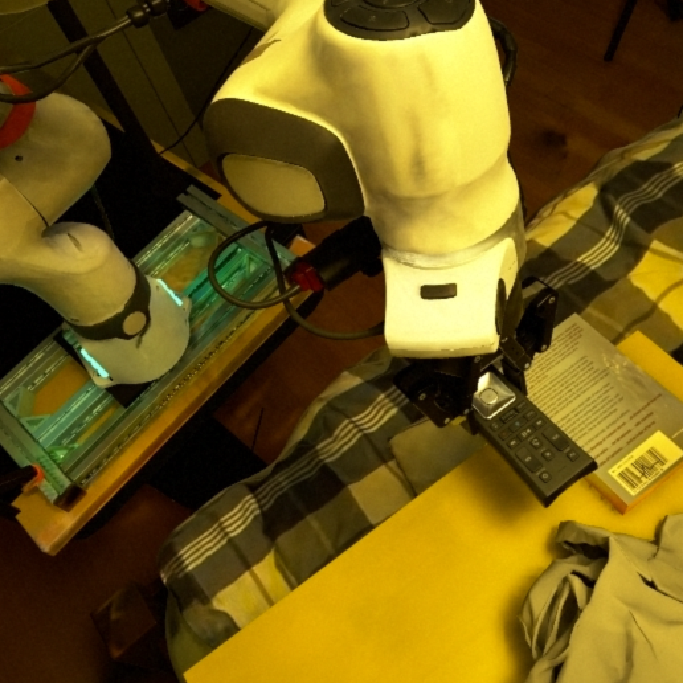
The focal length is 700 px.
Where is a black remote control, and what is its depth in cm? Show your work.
Pixel: (534, 448)
Opposite edges: (501, 457), (545, 414)
Apparent span = sqrt((545 - 501)^2 + (457 - 414)^2) = 62 px
True span ≈ 5.0 cm
Depth = focal length * true span / apparent span = 700 * 5.0 / 62 = 56.5 cm
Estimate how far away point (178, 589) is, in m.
1.09
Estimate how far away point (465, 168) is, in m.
0.35
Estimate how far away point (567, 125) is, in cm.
227.0
